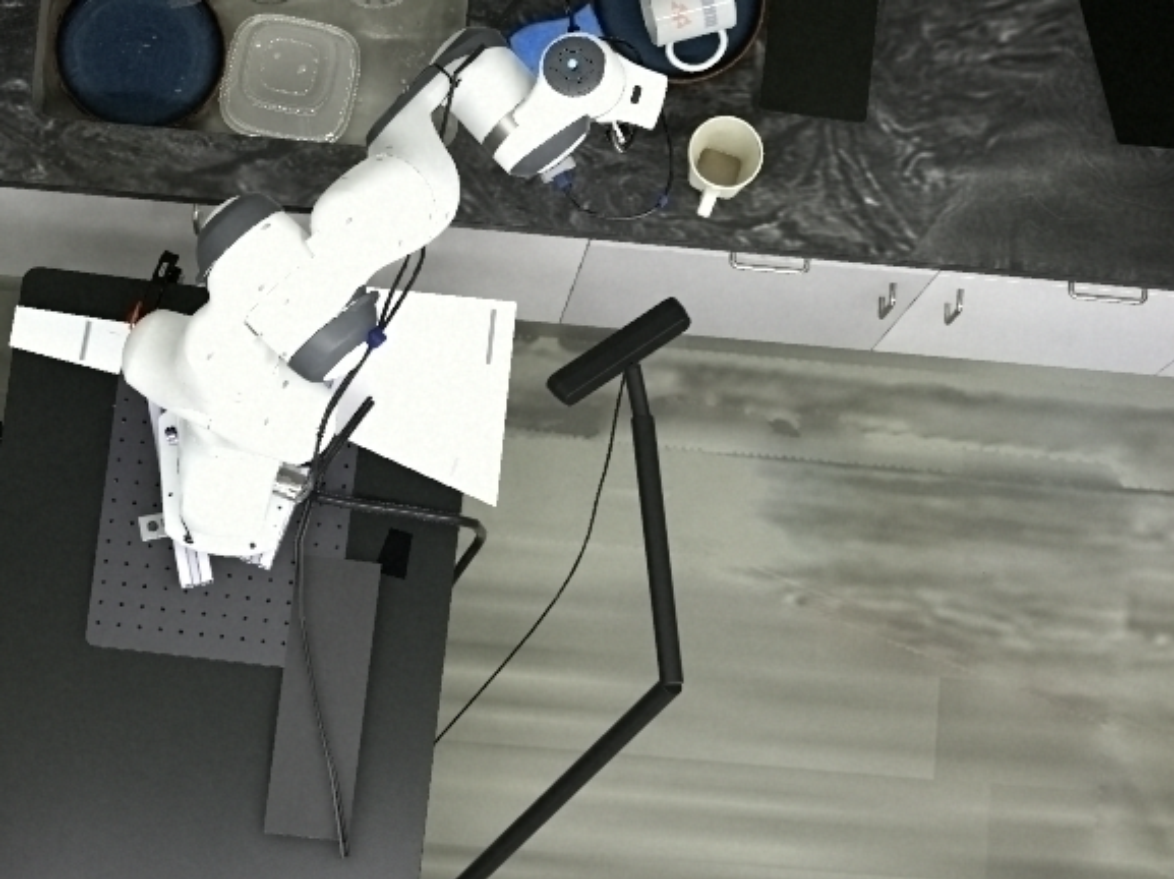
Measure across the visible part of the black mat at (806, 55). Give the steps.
Real size ≈ 13.5 cm
Opposite edges: (765, 51), (872, 62)
Apparent size = √((872 - 765)² + (62 - 51)²) = 108 px
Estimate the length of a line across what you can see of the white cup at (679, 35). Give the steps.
Real size ≈ 9.7 cm
Opposite edges: (649, 35), (726, 35)
Apparent size = 726 - 649 = 77 px
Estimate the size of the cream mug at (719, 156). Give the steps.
Real size ≈ 10.8 cm
Opposite edges: (689, 182), (754, 129)
Apparent size = √((754 - 689)² + (182 - 129)²) = 84 px
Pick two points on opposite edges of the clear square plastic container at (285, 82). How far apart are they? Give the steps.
Real size ≈ 16.7 cm
Opposite edges: (226, 67), (355, 93)
Apparent size = √((355 - 226)² + (93 - 67)²) = 132 px
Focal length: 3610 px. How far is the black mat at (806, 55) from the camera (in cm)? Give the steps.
Distance from the camera = focal length × real size / apparent size = 3610 × 13.5 / 108 = 451.2 cm
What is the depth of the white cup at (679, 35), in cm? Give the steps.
Distance from the camera = focal length × real size / apparent size = 3610 × 9.7 / 77 = 454.8 cm
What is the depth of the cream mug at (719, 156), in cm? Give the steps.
Distance from the camera = focal length × real size / apparent size = 3610 × 10.8 / 84 = 464.1 cm
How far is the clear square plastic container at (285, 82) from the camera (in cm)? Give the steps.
Distance from the camera = focal length × real size / apparent size = 3610 × 16.7 / 132 = 456.7 cm
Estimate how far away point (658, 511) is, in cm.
390.8
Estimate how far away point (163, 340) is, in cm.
403.9
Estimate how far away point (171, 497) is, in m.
4.408
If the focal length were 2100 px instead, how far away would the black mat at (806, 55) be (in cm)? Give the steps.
Distance from the camera = focal length × real size / apparent size = 2100 × 13.5 / 108 = 262.5 cm
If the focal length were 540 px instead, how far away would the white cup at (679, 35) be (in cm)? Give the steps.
Distance from the camera = focal length × real size / apparent size = 540 × 9.7 / 77 = 68.0 cm
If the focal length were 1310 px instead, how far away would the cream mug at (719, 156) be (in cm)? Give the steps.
Distance from the camera = focal length × real size / apparent size = 1310 × 10.8 / 84 = 168.4 cm
